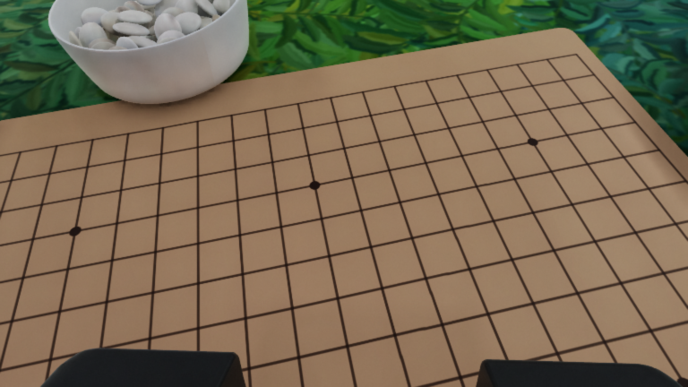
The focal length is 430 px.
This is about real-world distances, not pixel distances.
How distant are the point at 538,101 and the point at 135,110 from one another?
27.3 cm

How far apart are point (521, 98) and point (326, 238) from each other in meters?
0.17

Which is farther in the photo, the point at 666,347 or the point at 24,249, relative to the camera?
the point at 24,249

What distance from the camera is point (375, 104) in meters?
0.29

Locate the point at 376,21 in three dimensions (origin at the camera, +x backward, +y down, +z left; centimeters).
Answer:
(-35.1, -14.1, -2.7)

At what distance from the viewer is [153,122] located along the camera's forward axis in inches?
11.34

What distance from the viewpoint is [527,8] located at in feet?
1.16

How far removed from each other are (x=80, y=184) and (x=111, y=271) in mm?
69

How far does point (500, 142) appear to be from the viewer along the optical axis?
26.5 centimetres

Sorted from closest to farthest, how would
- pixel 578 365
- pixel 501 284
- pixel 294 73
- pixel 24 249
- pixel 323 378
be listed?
pixel 578 365, pixel 323 378, pixel 501 284, pixel 24 249, pixel 294 73

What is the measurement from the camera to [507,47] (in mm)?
320

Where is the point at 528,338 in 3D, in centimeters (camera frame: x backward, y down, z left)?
(-19.5, 6.6, -8.4)

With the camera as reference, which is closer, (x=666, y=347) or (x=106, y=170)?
(x=666, y=347)

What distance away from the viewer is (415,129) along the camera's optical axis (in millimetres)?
274

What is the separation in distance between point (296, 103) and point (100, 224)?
0.14 metres

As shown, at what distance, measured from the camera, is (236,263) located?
0.732ft

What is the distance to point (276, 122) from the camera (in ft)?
0.93

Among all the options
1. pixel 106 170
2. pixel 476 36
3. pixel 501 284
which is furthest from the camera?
pixel 476 36

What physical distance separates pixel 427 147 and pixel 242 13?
0.511 feet

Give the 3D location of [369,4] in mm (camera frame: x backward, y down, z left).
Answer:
(-365, -160, -22)

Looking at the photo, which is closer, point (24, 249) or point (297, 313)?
point (297, 313)

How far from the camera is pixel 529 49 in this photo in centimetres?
31.7

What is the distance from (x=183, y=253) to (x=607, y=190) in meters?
0.24
